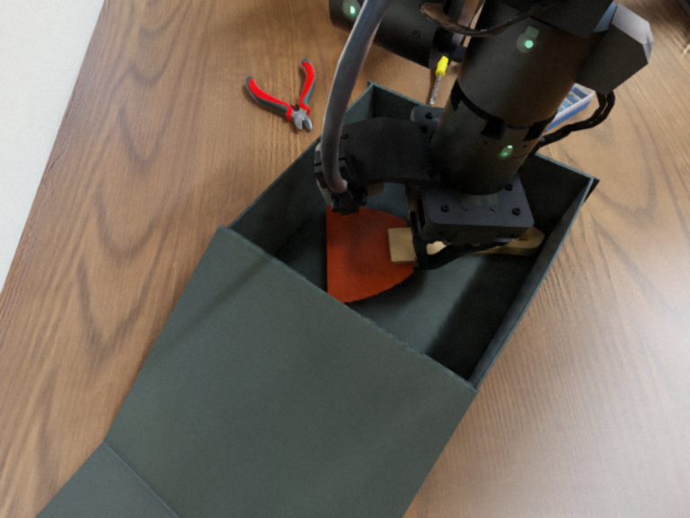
Looking at point (424, 409) and point (115, 508), the camera sits closer to point (424, 409).
In camera coordinates, point (472, 61) has a depth of 20.9 centimetres.
The actual distance between point (87, 159) and point (472, 61) is close to 42.0 centimetres.
